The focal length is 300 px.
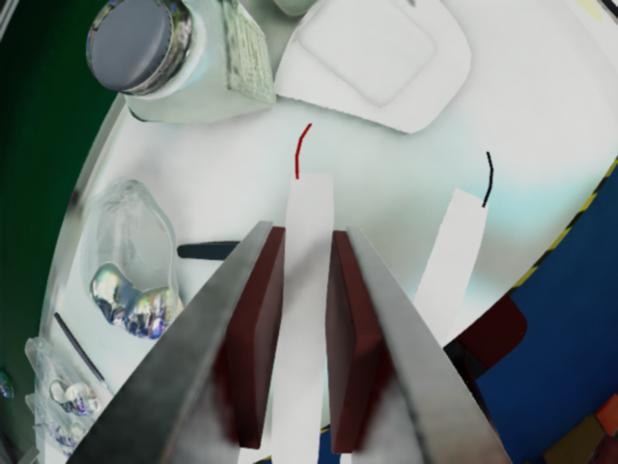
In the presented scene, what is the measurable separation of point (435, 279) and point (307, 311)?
33 millimetres

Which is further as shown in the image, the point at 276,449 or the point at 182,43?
the point at 182,43

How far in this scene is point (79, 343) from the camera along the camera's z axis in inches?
11.99

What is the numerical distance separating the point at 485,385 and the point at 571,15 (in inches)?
59.27

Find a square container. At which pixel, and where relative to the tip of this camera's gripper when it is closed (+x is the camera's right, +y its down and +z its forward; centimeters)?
[233,69], offset (-3.1, -7.8, 3.9)

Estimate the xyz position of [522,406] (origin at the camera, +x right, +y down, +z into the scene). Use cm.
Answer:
(119.0, 97.0, 120.0)

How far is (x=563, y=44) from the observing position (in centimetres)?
15.3

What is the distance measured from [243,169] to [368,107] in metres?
0.098

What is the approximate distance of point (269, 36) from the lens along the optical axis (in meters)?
0.183

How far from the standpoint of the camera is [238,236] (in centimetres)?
23.1

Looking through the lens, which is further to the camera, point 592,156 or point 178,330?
point 592,156

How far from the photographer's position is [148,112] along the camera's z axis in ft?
0.391

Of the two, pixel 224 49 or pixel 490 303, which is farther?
pixel 490 303

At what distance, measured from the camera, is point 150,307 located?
8.67 inches

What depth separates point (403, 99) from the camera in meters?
0.180

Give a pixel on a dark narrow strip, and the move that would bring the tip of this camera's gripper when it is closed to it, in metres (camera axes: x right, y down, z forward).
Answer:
[98, 374], offset (-0.287, 0.184, 0.240)

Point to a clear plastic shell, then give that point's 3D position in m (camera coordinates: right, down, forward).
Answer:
(126,244), at (-0.165, 0.011, 0.242)

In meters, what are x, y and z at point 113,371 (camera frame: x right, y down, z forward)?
(-0.255, 0.182, 0.310)

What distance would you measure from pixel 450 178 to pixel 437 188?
1.2 cm

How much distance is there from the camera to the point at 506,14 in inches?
6.09
